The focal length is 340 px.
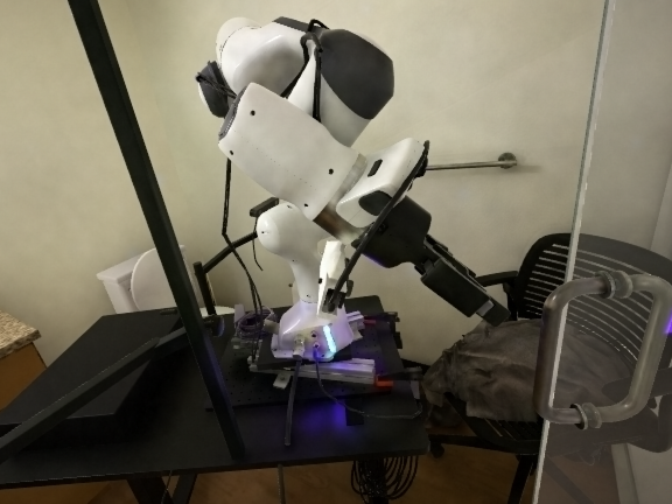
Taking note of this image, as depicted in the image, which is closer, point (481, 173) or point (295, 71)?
point (295, 71)

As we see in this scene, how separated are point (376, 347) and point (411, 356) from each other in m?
0.917

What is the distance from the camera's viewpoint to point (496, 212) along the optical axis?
1.311 m

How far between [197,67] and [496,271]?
5.573 ft

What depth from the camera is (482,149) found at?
124.7 centimetres

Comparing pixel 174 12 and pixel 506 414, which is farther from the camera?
pixel 174 12

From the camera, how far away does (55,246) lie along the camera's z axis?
1507 mm

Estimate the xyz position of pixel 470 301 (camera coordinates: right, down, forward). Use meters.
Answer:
(0.122, 0.046, 0.323)

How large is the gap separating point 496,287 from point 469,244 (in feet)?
0.680

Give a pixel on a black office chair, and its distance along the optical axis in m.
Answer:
(519,446), 0.929 m

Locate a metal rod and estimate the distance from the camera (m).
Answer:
[510, 158], 1.214 m

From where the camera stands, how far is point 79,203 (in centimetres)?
158.6

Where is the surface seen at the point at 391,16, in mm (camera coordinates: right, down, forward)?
(187, -820, 1202)

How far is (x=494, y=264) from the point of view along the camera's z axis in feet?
4.568

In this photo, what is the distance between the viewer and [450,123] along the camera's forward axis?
4.121ft

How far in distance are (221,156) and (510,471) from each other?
1.950m

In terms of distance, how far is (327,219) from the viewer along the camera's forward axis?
0.335 m

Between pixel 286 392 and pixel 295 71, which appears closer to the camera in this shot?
pixel 295 71

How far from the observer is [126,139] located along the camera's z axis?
0.428 m
